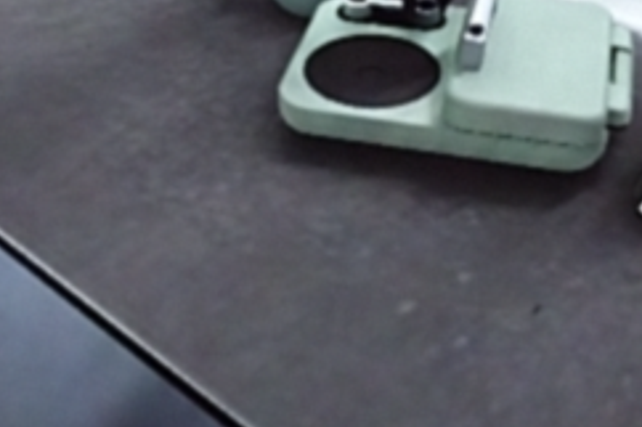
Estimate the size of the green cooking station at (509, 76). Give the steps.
Physical size ≈ 37.8 cm
Edge pixels: (297, 48), (630, 93)
Size in pixels = sqrt((630 - 297)^2 + (93 - 48)^2) = 336 px
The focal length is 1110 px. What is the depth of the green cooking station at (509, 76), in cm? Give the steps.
Depth = focal length * physical size / size in pixels = 1110 * 37.8 / 336 = 124.9 cm
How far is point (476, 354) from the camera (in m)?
0.98
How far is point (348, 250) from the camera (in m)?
1.10
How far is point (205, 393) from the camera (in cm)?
95.6
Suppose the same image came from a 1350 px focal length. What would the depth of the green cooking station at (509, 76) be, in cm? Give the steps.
Depth = focal length * physical size / size in pixels = 1350 * 37.8 / 336 = 151.9 cm
